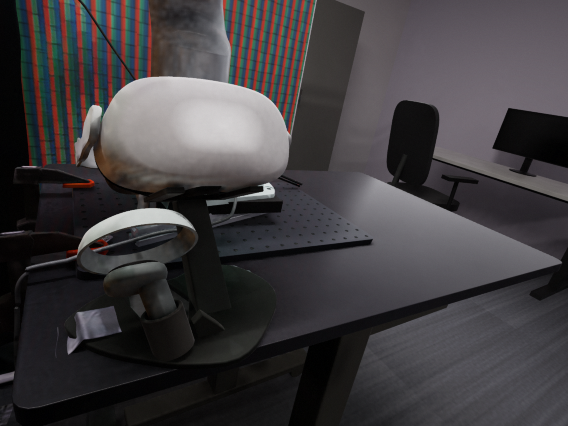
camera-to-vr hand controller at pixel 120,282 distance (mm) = 263
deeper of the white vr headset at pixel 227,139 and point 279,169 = point 279,169
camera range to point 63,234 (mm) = 378
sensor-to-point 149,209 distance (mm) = 251
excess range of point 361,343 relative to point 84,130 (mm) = 337
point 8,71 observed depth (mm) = 908
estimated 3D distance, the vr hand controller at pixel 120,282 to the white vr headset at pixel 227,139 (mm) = 140
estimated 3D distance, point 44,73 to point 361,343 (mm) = 1139
